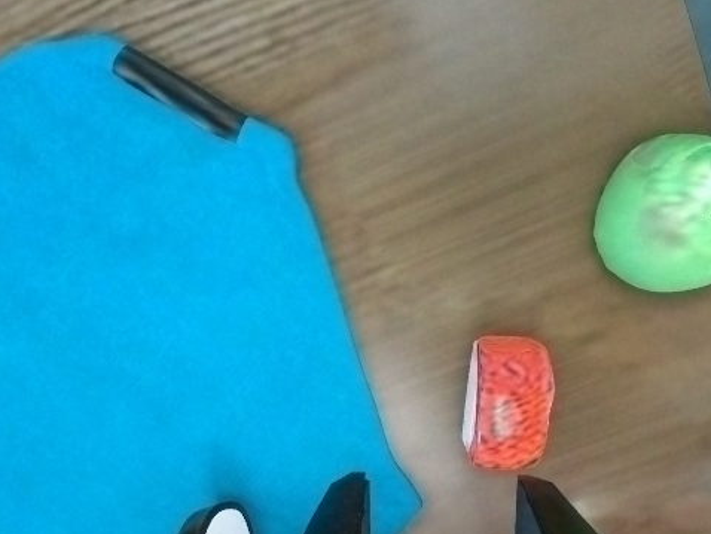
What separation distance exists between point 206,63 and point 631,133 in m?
0.177

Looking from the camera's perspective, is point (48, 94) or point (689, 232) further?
point (48, 94)

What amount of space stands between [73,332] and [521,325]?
20.2 centimetres

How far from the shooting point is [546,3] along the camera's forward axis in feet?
0.509

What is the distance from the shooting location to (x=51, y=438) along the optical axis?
208mm

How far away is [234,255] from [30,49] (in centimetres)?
10.9

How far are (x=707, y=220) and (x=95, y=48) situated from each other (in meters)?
0.239

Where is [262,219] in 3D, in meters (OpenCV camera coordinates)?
(-0.038, -0.019, 0.179)

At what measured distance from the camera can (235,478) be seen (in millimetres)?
199

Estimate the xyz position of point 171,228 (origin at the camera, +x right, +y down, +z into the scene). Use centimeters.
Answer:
(-7.6, -1.6, 18.5)

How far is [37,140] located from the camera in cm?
18.8

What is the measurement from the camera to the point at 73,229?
7.55 inches

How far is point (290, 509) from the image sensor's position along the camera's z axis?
0.197 meters

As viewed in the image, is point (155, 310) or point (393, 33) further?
point (155, 310)

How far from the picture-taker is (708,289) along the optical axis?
15.9cm

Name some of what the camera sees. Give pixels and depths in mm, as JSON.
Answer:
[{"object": "light green cabbage", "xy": [683, 204], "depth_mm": 132}]

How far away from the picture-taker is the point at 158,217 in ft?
0.609

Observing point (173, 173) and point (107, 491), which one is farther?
point (107, 491)
